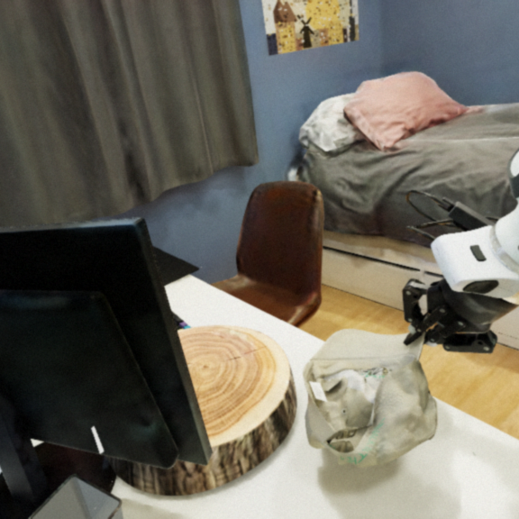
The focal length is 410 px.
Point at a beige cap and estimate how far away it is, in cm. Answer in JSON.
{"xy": [374, 374], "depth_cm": 59.2}
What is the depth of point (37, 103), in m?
1.427
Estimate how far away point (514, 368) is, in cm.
166.3
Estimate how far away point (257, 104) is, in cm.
213.0
